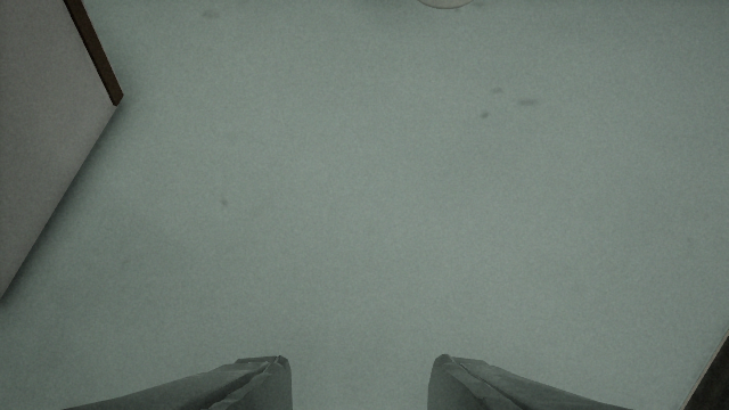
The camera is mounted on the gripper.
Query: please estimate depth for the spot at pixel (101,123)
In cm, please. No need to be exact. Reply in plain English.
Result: The spot at pixel (101,123) is at a depth of 19 centimetres.
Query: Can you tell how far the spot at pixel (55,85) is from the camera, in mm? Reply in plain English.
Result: The distance from the camera to the spot at pixel (55,85) is 167 millimetres.
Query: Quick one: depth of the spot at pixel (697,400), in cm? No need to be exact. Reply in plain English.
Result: The estimated depth of the spot at pixel (697,400) from the camera is 19 centimetres.
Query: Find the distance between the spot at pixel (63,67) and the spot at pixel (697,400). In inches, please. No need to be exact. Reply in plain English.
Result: In the real scene, the spot at pixel (63,67) and the spot at pixel (697,400) are separated by 6 inches, point to point.
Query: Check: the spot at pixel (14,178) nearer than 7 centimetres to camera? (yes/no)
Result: No.
